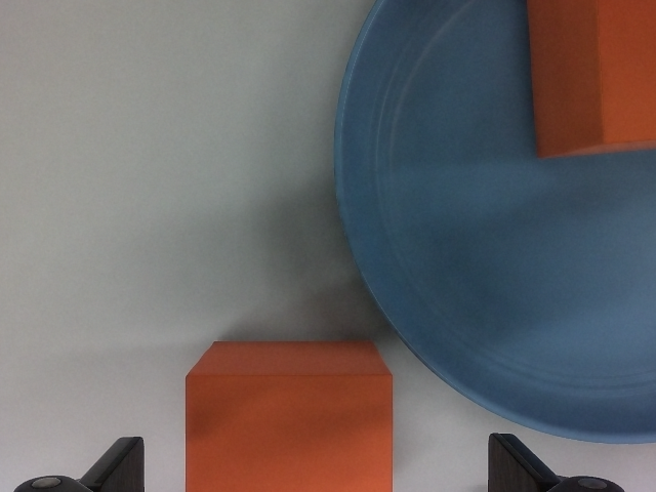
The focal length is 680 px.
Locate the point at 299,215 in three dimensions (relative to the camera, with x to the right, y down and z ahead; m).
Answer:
(-0.011, -0.012, 0.260)

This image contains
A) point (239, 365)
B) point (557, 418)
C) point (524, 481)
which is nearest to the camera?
point (524, 481)

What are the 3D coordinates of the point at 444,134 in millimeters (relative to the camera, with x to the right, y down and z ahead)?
(44, -42, 258)

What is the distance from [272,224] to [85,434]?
0.356 ft

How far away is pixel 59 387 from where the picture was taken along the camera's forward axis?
25.8 cm

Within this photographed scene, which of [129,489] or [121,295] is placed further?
[121,295]

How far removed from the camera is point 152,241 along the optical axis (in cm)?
25.9

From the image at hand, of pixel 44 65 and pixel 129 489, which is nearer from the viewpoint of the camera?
pixel 129 489

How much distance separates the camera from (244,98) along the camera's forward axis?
0.259 meters

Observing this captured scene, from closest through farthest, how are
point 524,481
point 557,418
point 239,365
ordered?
point 524,481, point 239,365, point 557,418

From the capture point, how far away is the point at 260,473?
0.200m

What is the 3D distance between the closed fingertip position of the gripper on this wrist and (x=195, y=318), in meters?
0.095

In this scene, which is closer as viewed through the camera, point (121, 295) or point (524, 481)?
point (524, 481)

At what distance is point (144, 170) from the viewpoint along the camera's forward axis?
10.17 inches

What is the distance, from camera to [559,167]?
25.9 cm

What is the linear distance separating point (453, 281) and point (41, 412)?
16.6 centimetres

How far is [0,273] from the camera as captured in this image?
0.257 m

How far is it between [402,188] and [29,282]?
0.485 feet

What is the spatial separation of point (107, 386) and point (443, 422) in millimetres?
131

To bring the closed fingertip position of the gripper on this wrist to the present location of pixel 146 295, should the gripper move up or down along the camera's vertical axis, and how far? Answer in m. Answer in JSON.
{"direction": "up", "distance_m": 0.038}

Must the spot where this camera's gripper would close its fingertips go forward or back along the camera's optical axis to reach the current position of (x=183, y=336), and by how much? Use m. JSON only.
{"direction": "forward", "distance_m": 0.076}

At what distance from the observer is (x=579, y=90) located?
212 mm

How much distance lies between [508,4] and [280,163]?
0.345 feet

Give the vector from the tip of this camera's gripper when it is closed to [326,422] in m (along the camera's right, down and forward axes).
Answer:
(0.003, -0.005, 0.017)

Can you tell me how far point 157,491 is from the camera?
0.852 ft

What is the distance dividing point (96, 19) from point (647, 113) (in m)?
0.196

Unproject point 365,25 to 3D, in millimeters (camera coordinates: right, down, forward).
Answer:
(13, -75, 230)
